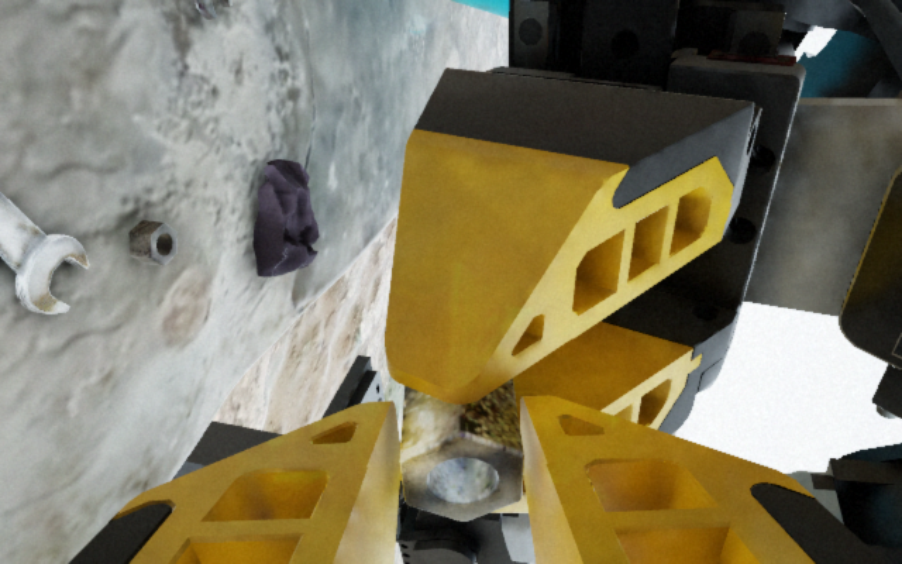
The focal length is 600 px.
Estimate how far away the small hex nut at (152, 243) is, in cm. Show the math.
Actual size ~ 1.9 cm
Opposite edges: (150, 264), (155, 221)
Apparent size = sqrt((155 - 150)**2 + (264 - 221)**2) = 43 px
Depth = focal length * actual size / apparent size = 600 * 1.9 / 43 = 26.5 cm
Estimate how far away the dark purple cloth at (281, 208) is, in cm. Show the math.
Actual size ~ 7.0 cm
Opposite edges: (274, 159), (290, 271)
Apparent size = sqrt((290 - 274)**2 + (271 - 159)**2) = 113 px
Depth = focal length * actual size / apparent size = 600 * 7.0 / 113 = 37.2 cm
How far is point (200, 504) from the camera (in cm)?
6.5
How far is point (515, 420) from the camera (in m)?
0.088
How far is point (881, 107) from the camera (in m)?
0.122
